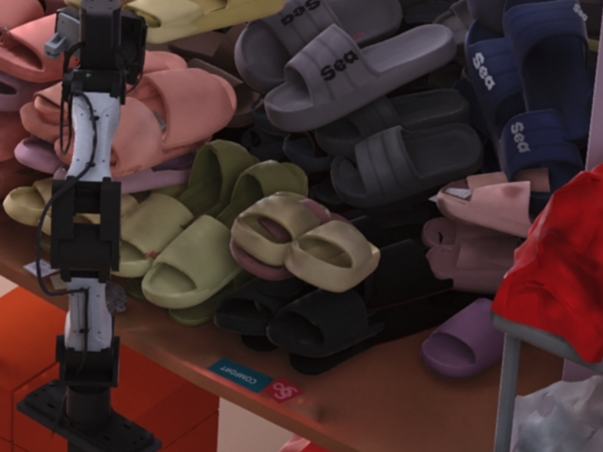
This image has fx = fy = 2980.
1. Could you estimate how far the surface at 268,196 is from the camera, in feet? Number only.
14.4
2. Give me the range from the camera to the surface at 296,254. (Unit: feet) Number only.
13.8
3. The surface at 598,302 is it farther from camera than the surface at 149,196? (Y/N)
N
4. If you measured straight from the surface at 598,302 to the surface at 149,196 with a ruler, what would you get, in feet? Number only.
3.0
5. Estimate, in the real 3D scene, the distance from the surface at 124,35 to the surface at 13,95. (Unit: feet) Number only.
1.4
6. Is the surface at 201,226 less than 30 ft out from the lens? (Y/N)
Y
